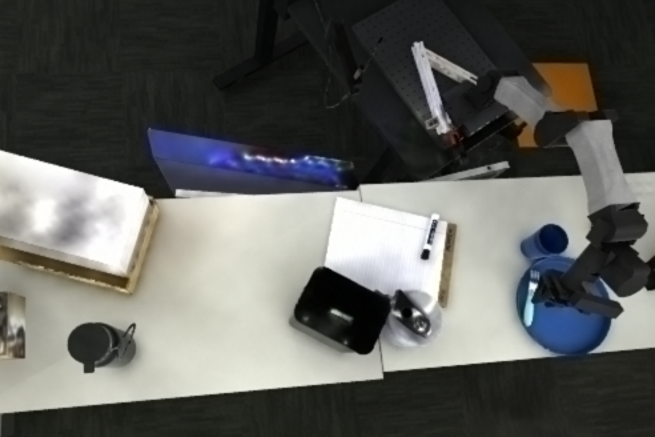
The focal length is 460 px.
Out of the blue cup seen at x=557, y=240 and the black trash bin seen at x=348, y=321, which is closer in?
The black trash bin is closer to the camera.
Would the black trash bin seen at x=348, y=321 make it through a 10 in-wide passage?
yes
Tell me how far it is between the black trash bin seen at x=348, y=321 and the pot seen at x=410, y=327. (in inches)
Roughly 6.8 in.
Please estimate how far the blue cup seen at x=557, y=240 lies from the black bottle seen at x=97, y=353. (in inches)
My estimate is 42.0 in.
